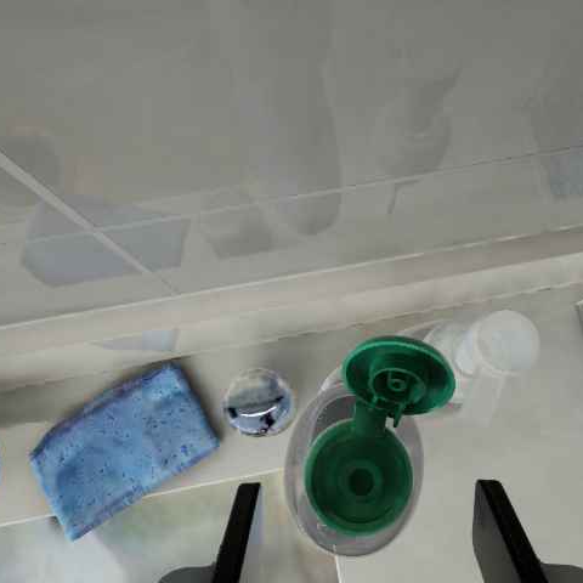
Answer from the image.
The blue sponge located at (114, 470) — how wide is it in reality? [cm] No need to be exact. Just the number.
7
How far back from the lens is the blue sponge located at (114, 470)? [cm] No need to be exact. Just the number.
34
